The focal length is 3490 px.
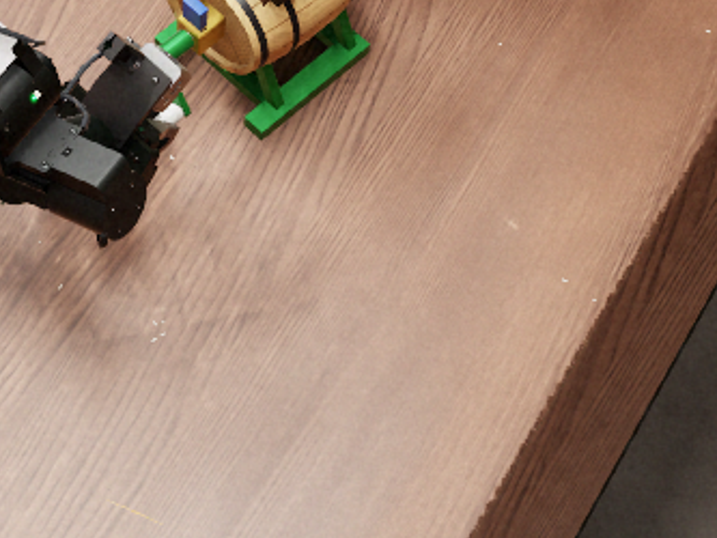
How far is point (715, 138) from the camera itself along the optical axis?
303.3 centimetres

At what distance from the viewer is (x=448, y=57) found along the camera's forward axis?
3.058 metres

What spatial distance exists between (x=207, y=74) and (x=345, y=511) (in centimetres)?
43.4

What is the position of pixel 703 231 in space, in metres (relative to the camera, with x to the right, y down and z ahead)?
(0.294, -0.032, 2.987)

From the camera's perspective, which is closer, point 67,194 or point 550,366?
point 67,194

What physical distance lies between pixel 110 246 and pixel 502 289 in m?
0.333

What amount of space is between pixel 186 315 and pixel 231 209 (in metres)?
0.109

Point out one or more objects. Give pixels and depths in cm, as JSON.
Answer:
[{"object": "churn", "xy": [235, 44], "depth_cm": 292.7}]

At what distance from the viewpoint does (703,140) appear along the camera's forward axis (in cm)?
303.1

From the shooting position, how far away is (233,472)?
112.15 inches

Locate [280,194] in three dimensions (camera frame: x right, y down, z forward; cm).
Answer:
(-6.6, -6.3, 298.0)

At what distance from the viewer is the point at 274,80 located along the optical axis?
2.987 meters

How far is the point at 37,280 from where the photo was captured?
2925 mm

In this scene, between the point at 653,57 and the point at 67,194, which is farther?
the point at 653,57

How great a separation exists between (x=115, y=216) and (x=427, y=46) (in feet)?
1.467

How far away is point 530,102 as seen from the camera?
3.040 m

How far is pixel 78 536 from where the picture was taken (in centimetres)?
281.2

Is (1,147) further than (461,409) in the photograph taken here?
No
